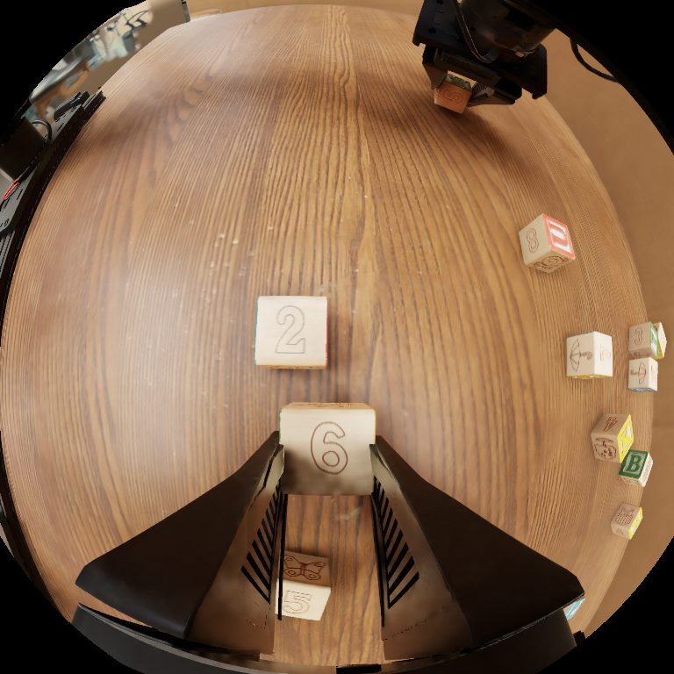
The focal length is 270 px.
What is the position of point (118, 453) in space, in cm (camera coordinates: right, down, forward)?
(-13.8, 7.3, 11.9)

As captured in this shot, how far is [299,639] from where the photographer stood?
0.340ft

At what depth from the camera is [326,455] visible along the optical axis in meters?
0.079

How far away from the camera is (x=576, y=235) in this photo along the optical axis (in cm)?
17.6

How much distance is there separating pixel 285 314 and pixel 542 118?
46.8 cm

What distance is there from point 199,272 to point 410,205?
0.459 feet

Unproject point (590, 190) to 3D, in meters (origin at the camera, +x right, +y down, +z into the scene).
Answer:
(0.325, -0.189, 0.198)

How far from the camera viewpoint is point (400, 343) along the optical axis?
14.4 centimetres

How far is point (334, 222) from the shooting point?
0.154 meters

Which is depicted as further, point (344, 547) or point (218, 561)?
point (344, 547)

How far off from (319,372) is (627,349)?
311 millimetres

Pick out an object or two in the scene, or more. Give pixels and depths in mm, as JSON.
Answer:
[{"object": "alphabet block", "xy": [326, 431], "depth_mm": 80}]

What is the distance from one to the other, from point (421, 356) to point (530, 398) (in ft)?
0.289

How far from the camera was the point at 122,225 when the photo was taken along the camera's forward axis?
144 millimetres

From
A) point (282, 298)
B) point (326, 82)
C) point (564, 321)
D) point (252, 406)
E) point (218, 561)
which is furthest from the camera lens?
point (326, 82)

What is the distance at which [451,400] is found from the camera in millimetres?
141

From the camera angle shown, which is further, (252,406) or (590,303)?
(590,303)

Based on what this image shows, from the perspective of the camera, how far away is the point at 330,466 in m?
0.079
